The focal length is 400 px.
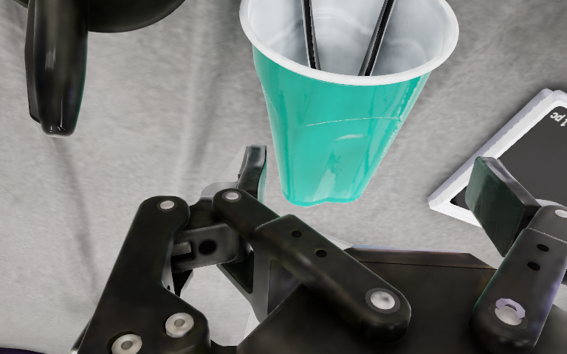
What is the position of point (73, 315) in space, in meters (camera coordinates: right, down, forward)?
(-0.267, 0.176, 0.506)

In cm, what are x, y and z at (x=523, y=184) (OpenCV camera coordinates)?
(17.5, 0.5, 29.1)

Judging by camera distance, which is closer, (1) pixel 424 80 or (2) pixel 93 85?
(1) pixel 424 80

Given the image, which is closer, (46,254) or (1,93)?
(1,93)

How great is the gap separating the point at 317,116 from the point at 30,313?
51.3cm

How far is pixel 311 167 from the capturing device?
213mm

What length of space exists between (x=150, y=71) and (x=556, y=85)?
0.261 m

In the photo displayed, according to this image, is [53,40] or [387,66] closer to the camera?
[53,40]

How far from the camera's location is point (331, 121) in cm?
17.6

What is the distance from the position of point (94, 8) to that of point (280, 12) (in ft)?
0.334

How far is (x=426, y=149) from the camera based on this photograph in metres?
0.294

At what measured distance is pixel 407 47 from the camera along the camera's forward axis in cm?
21.3

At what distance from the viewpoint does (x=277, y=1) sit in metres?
0.207

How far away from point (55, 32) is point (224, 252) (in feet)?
0.265

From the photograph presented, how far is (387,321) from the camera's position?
7.6 centimetres

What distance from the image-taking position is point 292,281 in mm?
111

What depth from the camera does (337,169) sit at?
0.219 metres

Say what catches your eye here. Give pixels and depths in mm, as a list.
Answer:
- black plastic utensil (375,40): 213 mm
